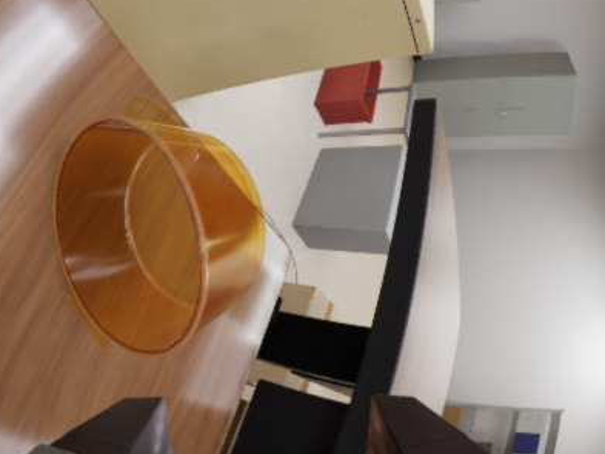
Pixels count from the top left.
fingertip aim correction toward the transparent cup located at (133, 245) (cm; count right and up as positive): (-6.9, 3.9)
tool tip to the transparent cup located at (133, 245) along axis (cm): 8.2
TCP to the point at (50, 388) along tool axis (cm): 4.4
the point at (50, 388) left-right offset from the jaws (cm; positive means right): -10.1
